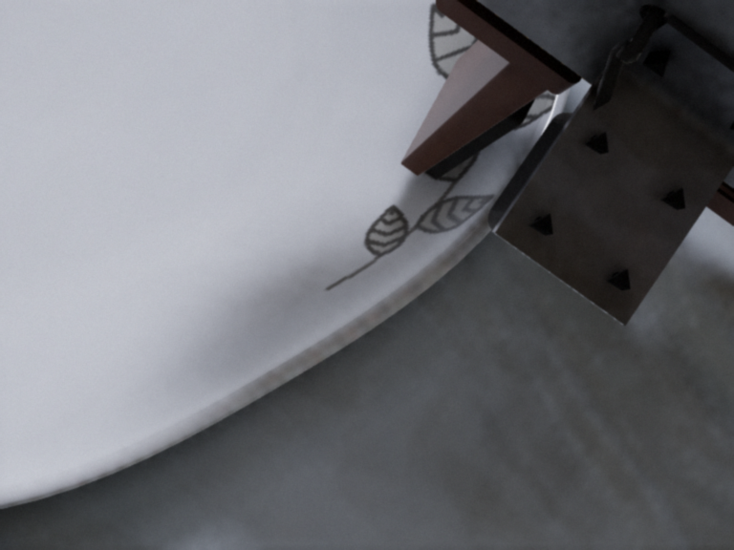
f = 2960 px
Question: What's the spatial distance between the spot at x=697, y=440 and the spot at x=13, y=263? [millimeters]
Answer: Approx. 138 mm.

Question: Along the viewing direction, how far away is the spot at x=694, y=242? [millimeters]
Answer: Approx. 563 mm.

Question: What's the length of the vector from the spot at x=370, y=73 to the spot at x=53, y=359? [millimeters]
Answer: Approx. 87 mm.

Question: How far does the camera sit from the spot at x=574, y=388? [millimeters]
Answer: Approx. 571 mm.

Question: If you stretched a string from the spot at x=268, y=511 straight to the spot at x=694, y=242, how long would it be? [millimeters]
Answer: Approx. 96 mm.

